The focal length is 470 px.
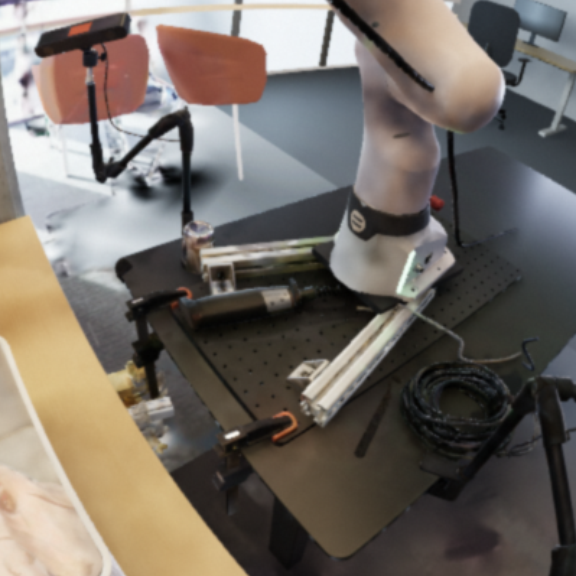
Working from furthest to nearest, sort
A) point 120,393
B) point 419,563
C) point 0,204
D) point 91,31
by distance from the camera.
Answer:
point 419,563 → point 120,393 → point 0,204 → point 91,31

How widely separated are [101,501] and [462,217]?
909 millimetres

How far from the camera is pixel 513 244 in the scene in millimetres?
952

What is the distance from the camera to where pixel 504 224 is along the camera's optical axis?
101.2 cm

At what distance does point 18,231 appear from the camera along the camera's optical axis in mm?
826

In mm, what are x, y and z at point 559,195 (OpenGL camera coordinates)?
(768, 255, -1169)

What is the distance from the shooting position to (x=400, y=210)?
0.619m

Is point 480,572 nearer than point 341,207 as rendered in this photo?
No

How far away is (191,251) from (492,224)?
67.8cm

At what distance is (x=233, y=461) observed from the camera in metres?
0.564

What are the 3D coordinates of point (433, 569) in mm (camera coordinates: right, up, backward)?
(373, -805, -1130)

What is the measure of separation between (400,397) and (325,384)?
4.69 inches

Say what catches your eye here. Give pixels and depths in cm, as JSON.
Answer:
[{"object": "black cable coil", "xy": [494, 406], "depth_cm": 59.6}, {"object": "shiny metallic cylinder", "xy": [197, 234], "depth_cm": 76.1}]

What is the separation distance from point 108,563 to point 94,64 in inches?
27.55

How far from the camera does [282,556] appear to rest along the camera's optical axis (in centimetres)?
109.1

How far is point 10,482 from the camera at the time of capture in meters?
0.418

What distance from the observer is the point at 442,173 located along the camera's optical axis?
3.843 feet

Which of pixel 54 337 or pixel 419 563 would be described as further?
pixel 419 563
